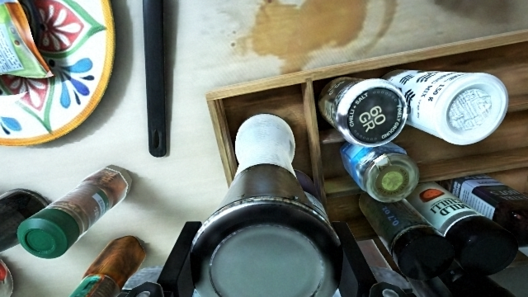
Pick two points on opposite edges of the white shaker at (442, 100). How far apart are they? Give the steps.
Actual size ~ 5.2 cm
Endpoints: (441, 138), (444, 71)
Size in the image = sqrt((444 - 441)**2 + (138 - 71)**2) = 67 px
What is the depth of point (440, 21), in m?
0.270
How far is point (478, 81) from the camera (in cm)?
17.2
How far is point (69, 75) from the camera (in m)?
0.273
